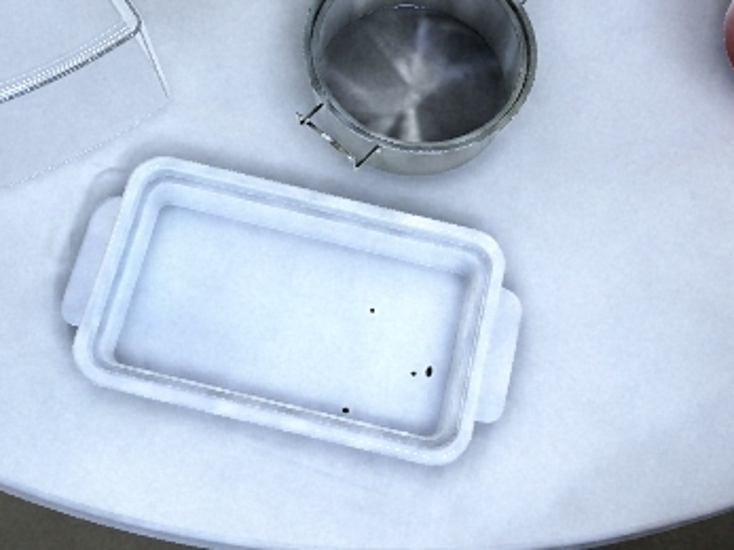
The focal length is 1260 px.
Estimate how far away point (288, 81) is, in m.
0.568
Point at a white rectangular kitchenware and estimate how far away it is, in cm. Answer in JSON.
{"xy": [417, 352], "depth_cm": 52.1}
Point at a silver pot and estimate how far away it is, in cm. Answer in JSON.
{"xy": [470, 64], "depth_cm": 57.7}
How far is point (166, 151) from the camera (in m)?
0.550
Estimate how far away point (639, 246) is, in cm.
54.9
